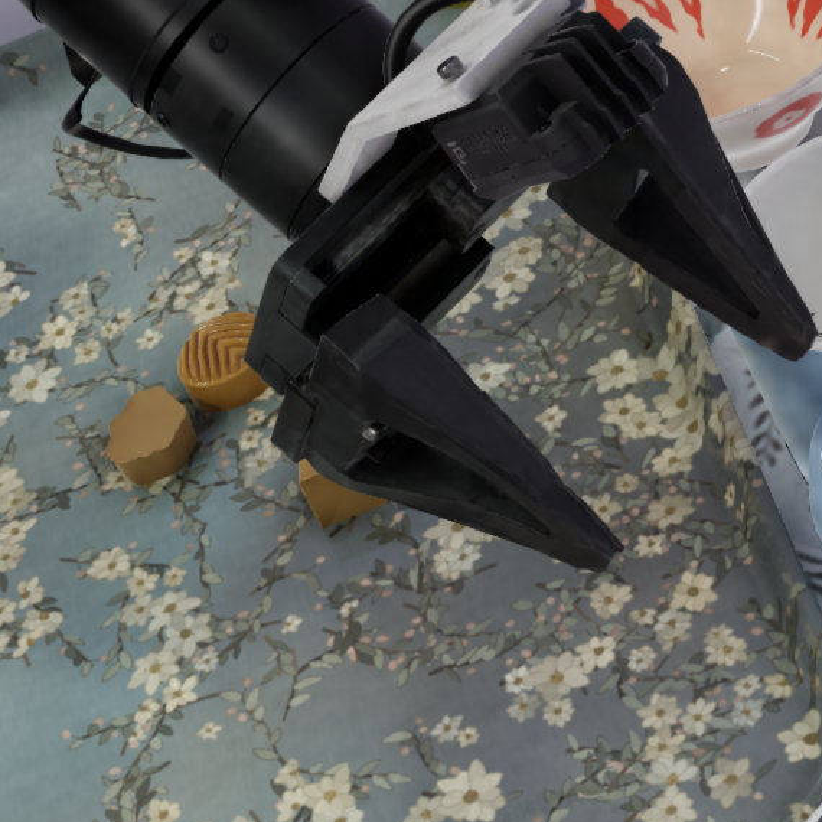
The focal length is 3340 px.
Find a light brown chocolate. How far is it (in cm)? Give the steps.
Location: (143, 427)
Edges: (119, 469), (183, 405)
Apparent size = √((183 − 119)² + (469 − 405)²) = 91 px
Actual size ≈ 2.7 cm
Distance from the camera = focal length × actual size ÷ apparent size = 3340 × 2.7 ÷ 91 = 99.1 cm
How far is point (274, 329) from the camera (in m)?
0.78
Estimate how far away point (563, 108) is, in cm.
71.0
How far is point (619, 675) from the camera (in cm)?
92.3
